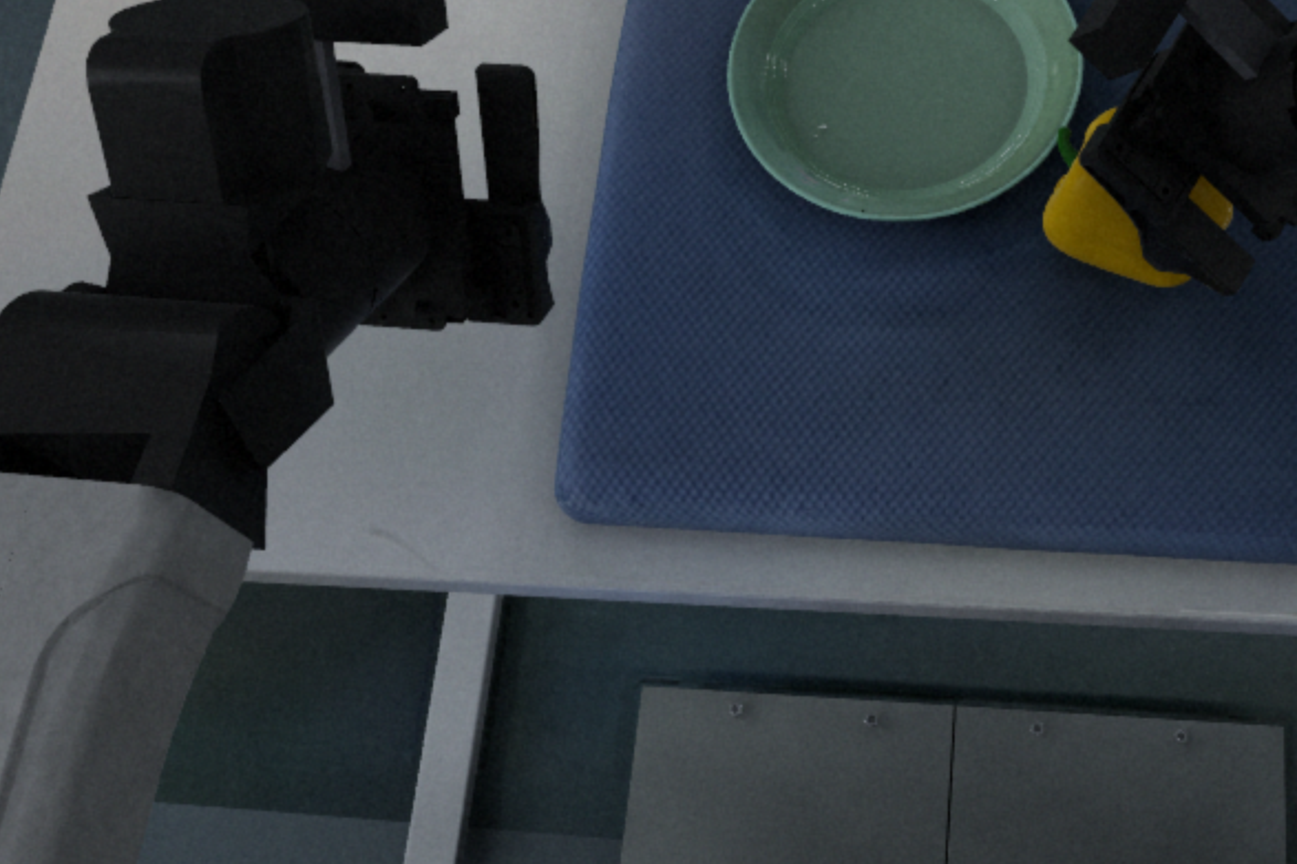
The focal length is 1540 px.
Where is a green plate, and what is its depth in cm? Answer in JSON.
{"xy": [920, 62], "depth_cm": 89.0}
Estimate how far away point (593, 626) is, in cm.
176.5
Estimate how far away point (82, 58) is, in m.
1.006
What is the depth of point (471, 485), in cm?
88.2
